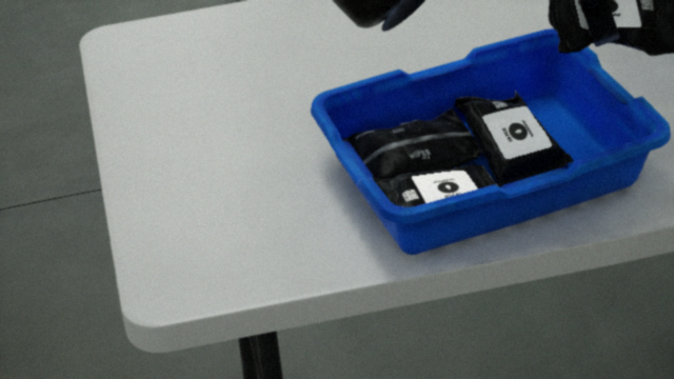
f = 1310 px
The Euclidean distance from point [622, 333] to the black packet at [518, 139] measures 96 centimeters.
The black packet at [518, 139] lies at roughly 142 centimeters from the camera.
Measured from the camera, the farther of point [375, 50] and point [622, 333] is point [622, 333].
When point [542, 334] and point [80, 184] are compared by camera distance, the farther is point [80, 184].
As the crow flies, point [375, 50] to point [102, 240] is 109 centimeters.
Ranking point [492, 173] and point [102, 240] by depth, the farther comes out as point [102, 240].
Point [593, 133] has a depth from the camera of 146 centimeters.
